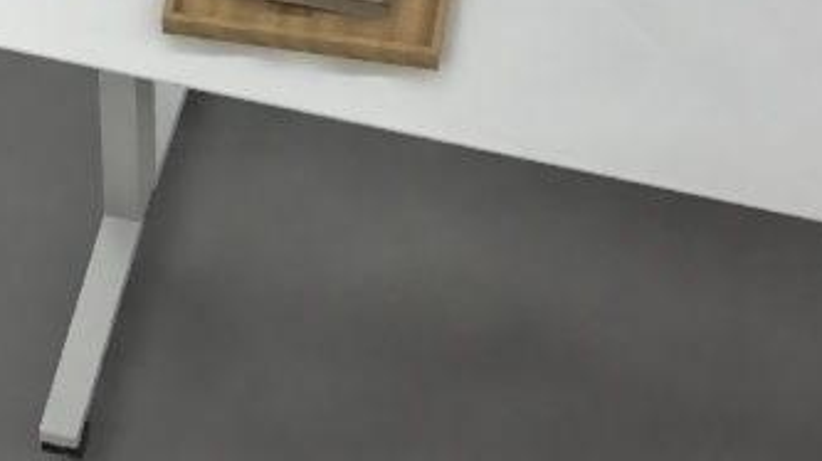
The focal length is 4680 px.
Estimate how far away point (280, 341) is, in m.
5.10
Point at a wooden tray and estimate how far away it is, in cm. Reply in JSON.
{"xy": [383, 53], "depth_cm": 434.0}
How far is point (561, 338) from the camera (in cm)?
511.0
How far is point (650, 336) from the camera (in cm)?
511.4
